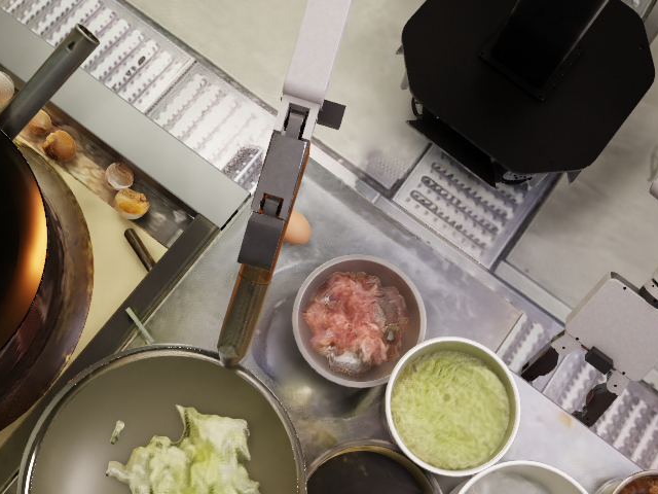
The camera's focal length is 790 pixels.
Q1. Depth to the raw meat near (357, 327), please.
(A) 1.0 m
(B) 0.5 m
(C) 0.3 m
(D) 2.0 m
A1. (A)

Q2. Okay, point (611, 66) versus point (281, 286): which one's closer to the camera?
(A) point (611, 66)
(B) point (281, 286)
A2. (B)

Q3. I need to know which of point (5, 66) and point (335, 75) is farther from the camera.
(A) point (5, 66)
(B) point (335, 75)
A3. (B)

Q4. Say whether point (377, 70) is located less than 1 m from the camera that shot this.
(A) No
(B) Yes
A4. (A)

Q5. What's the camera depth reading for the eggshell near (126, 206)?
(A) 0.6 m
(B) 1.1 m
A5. (B)

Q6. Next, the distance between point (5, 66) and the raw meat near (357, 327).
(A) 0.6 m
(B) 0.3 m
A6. (A)

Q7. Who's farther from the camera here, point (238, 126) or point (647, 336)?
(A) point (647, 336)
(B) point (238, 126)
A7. (B)

